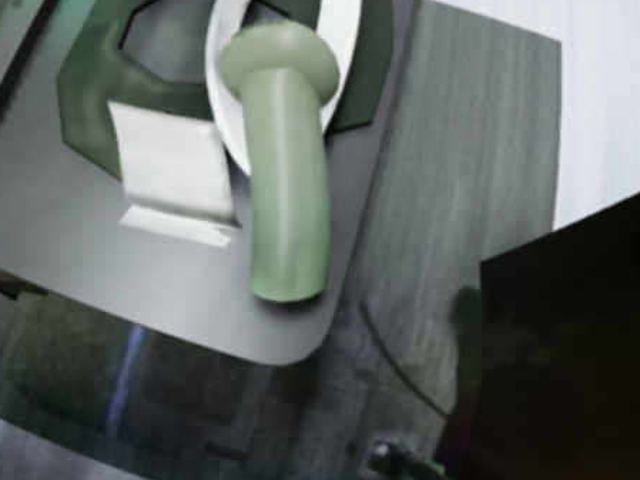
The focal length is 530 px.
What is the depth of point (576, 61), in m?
1.153
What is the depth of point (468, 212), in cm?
104.1
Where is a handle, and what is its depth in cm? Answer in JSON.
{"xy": [282, 67], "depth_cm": 16.4}
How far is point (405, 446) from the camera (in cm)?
89.5
